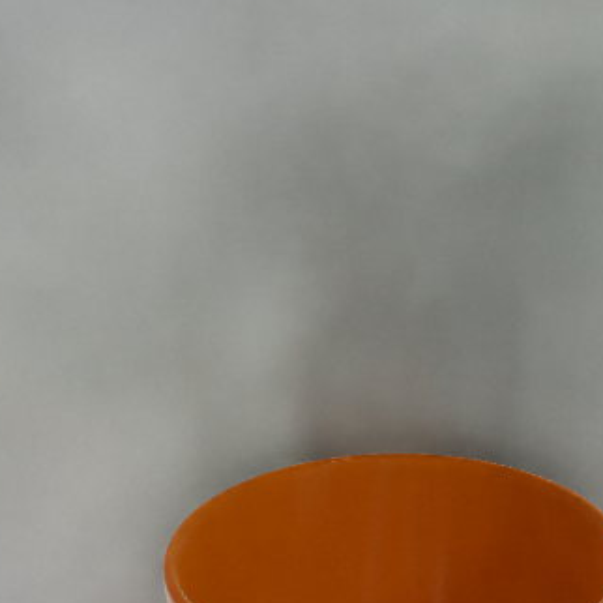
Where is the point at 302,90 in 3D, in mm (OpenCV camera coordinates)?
(0, -38, 131)

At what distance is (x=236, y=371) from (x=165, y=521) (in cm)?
3.2

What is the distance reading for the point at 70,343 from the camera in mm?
137

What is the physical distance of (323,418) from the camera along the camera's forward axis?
13.5 centimetres

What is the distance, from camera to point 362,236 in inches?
5.18

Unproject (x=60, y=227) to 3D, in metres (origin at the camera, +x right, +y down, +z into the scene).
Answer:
(-0.043, -0.013, 0.135)

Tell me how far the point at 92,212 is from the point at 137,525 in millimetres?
60

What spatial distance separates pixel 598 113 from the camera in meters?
0.127

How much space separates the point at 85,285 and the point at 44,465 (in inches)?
1.39

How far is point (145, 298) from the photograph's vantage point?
0.443 feet

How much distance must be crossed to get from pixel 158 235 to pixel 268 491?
5.1 centimetres

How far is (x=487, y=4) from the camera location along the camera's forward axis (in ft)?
0.419

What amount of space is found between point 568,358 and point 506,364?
0.46 inches

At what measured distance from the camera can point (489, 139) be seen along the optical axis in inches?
5.07

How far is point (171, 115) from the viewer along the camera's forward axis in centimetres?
13.3

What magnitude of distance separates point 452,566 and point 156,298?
74mm

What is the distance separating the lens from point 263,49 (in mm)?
131

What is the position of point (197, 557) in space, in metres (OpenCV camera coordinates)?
(-0.016, 0.039, 0.109)
